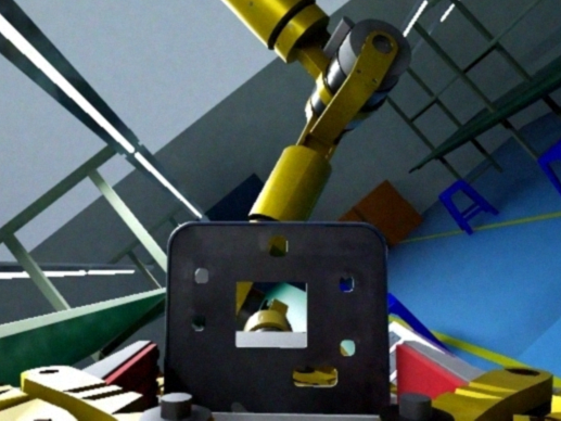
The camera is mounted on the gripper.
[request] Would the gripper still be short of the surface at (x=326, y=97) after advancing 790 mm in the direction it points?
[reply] No
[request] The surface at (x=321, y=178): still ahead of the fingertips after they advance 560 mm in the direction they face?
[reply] No
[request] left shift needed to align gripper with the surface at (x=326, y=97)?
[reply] No
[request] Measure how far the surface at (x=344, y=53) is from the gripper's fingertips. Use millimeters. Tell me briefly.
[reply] 415 mm from the fingertips.
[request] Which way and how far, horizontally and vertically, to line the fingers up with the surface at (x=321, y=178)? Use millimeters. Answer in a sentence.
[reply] Shift it 63 mm to the right and 132 mm up.
